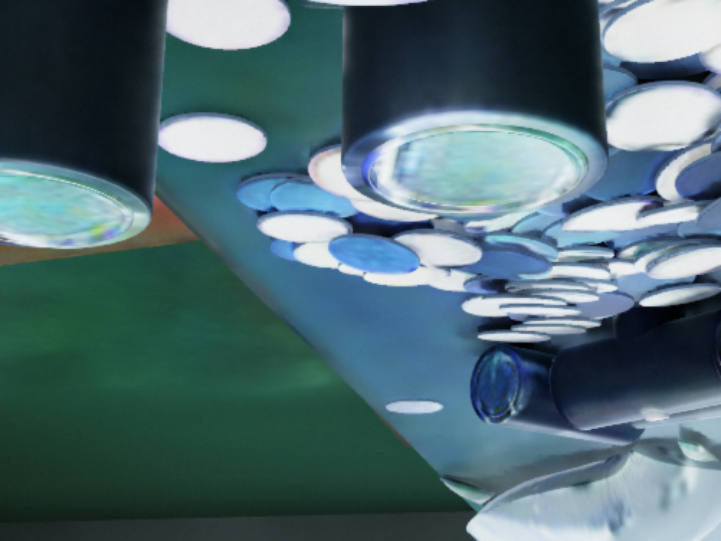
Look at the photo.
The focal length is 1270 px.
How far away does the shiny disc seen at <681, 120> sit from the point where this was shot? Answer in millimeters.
I'd say 424 millimeters.
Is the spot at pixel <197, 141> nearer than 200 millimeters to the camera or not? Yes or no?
No
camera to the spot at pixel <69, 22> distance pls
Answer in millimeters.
234 millimeters or so.
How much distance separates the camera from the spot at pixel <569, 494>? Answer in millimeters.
I'd estimate 1087 millimeters.
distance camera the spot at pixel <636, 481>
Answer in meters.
1.031 meters or so.
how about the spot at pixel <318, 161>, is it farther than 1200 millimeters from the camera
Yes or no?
No
